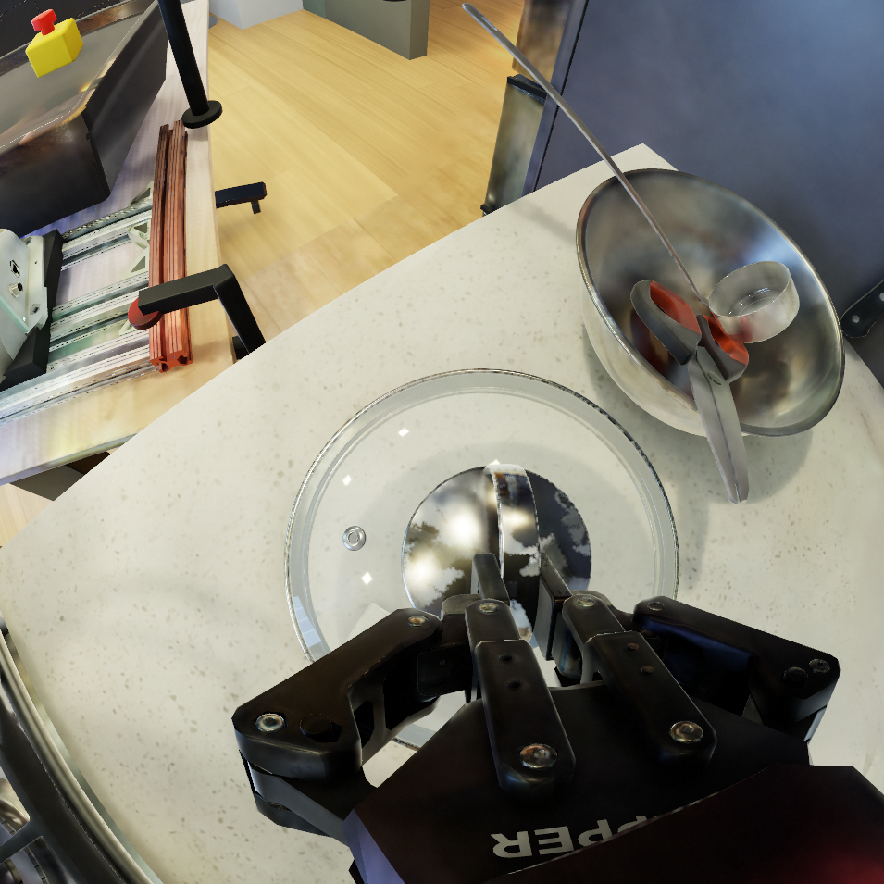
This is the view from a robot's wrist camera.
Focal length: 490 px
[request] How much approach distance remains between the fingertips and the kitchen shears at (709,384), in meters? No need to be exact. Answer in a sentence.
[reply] The gripper's remaining advance to be level with the kitchen shears at (709,384) is 0.06 meters.
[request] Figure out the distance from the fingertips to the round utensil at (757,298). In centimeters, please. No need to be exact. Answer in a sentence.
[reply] Right now, the round utensil at (757,298) is 29 centimeters from the gripper tips.
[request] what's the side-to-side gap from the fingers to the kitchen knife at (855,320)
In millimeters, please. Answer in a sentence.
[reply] The left/right displacement of the kitchen knife at (855,320) relative to the tool tip is 334 millimeters right.
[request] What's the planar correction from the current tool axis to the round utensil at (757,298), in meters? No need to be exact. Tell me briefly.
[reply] Move 0.22 meters right and 0.13 meters up.
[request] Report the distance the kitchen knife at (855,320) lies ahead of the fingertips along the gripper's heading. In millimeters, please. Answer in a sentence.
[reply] The approach depth from the fingertips to the kitchen knife at (855,320) is about 140 millimeters.
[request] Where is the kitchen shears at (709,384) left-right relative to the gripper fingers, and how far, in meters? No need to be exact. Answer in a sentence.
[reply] In the left-right direction, the kitchen shears at (709,384) is displaced from the claw by 0.12 meters right.
